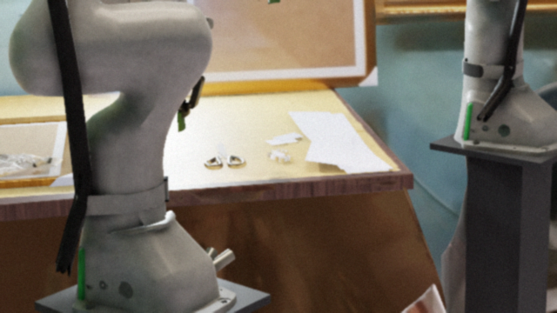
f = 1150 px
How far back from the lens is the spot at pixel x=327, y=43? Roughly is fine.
2.7 m.

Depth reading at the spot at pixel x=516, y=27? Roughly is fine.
2.1 m.

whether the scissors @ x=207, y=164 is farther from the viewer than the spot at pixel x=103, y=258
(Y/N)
Y.

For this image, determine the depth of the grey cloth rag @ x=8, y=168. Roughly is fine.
2.1 m.

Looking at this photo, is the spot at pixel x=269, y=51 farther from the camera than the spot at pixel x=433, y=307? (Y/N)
Y.

